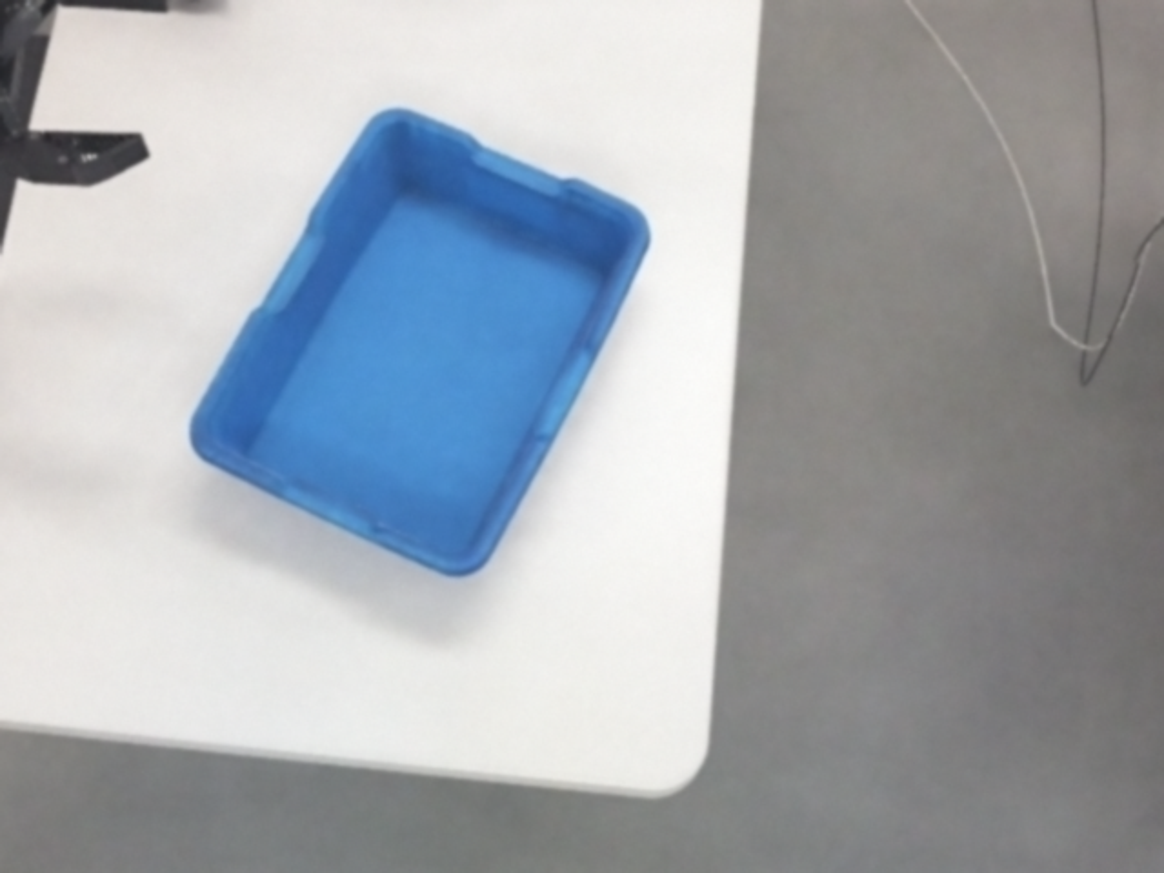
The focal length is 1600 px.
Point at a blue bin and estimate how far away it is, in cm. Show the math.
Pixel: (386, 277)
Edges: (327, 521), (509, 156)
Size in the image = √((509 − 327)² + (521 − 156)²) = 408 px
Actual size ≈ 31.8 cm
Depth = focal length × actual size / size in the image = 1600 × 31.8 / 408 = 124.7 cm
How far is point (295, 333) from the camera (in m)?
1.225
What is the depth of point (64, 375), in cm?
123.9
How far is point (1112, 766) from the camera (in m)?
1.922
